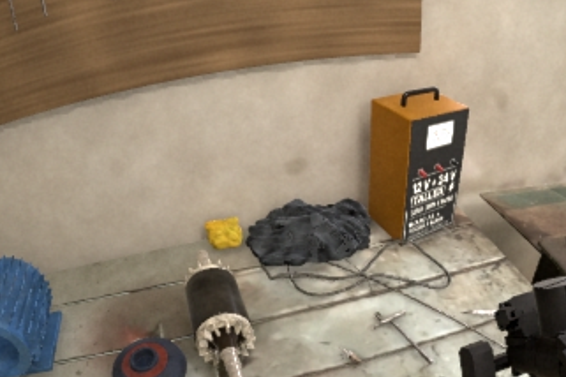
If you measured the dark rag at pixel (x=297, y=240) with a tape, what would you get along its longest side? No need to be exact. 0.37 meters
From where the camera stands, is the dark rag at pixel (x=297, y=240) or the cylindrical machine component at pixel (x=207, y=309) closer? the cylindrical machine component
